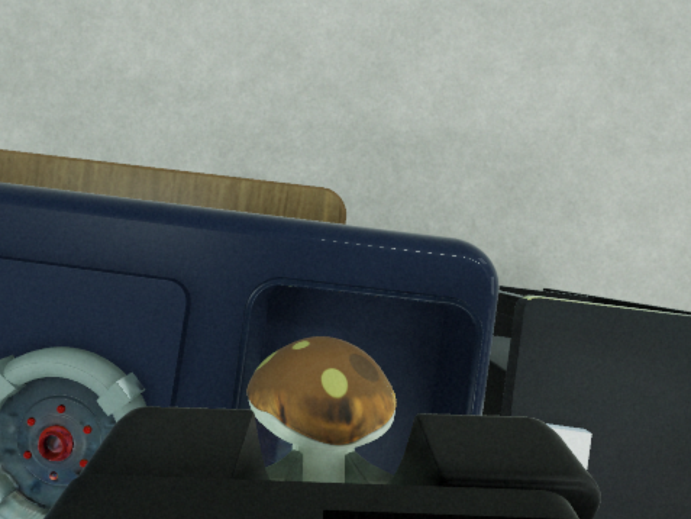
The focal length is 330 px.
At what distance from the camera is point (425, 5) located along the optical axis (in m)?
0.868

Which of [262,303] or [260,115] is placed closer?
[262,303]

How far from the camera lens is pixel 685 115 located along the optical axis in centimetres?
91.9

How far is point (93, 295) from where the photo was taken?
0.133m

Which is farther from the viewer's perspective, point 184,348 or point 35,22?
point 35,22

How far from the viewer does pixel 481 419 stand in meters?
0.051

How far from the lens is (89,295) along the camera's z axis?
13.3cm

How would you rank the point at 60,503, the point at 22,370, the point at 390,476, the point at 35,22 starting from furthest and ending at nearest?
the point at 35,22, the point at 22,370, the point at 390,476, the point at 60,503

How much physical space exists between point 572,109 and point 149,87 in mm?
1086

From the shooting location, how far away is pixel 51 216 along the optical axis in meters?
0.134

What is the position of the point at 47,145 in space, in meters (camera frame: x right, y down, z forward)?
(-0.811, -0.305, 0.806)

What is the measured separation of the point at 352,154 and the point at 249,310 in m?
0.783

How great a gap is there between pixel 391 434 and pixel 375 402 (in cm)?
8.1

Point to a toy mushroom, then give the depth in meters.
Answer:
[300, 397], 0.107 meters

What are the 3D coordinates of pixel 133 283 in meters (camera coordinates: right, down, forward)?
(-0.093, 0.010, 0.134)

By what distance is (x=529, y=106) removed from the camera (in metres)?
0.892

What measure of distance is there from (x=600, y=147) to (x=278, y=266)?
1043mm

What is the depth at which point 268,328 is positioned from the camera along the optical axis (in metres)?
0.173
